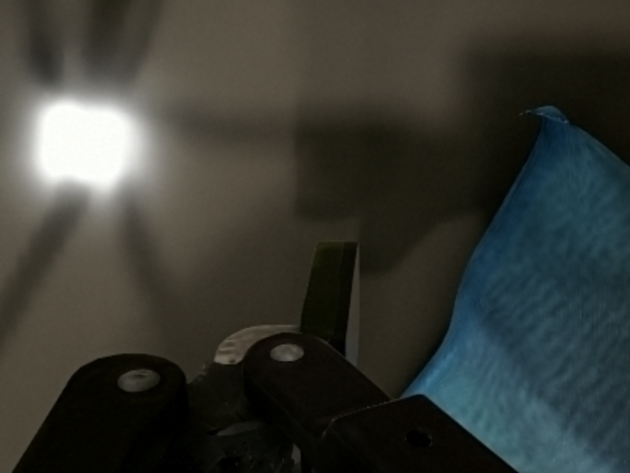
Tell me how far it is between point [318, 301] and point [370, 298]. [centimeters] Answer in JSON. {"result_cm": 4.7}
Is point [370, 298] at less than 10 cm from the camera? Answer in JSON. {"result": false}
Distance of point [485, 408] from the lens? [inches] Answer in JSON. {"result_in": 6.7}
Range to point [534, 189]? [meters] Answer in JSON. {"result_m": 0.152}
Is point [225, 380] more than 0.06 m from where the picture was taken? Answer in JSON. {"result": true}
